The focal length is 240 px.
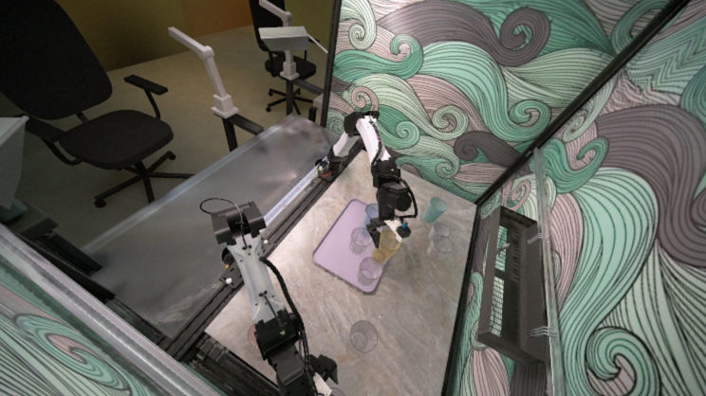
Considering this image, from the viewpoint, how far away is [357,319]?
0.804 meters

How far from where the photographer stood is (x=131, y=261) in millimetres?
775

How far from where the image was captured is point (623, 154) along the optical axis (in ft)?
1.975

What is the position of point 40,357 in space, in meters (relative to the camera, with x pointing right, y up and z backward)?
(-0.283, -0.145, -0.212)

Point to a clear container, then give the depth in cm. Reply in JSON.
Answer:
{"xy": [366, 337], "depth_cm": 76.2}

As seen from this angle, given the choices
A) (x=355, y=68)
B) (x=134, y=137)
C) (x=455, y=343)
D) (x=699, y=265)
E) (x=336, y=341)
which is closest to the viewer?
(x=699, y=265)

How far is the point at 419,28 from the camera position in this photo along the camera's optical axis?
3.180ft

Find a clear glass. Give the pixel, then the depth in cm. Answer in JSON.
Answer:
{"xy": [359, 247], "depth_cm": 89.4}

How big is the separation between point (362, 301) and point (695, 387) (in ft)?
2.232

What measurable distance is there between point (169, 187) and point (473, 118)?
2.143m

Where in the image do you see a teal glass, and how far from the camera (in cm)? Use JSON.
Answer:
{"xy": [430, 217], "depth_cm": 109.9}

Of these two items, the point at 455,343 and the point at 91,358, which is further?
the point at 455,343

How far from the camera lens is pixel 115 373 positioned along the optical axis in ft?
0.958

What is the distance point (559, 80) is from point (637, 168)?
50.5 centimetres

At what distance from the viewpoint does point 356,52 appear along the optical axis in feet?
3.723

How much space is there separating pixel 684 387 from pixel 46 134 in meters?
2.108

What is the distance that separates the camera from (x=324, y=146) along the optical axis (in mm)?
1353

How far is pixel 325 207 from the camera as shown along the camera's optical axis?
107.8cm

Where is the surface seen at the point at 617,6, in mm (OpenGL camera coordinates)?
(782, 569, -725)

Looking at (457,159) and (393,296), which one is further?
(457,159)
